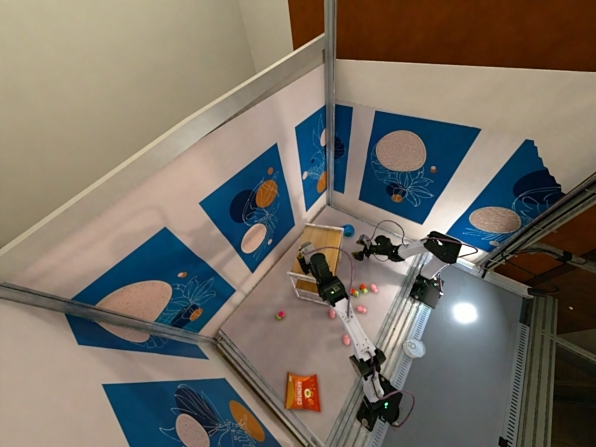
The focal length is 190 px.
Report the depth value at the packet near x=298, y=391.
Answer: 883mm
Report the depth value at pixel x=70, y=372.
Answer: 367mm
Report the depth value at pixel x=288, y=385.
Answer: 912mm
Report the depth value at the silver can near x=415, y=345.
Answer: 894mm
Report the depth value at pixel x=286, y=130.
Answer: 880mm
Report the depth value at pixel x=549, y=2.
Answer: 546mm
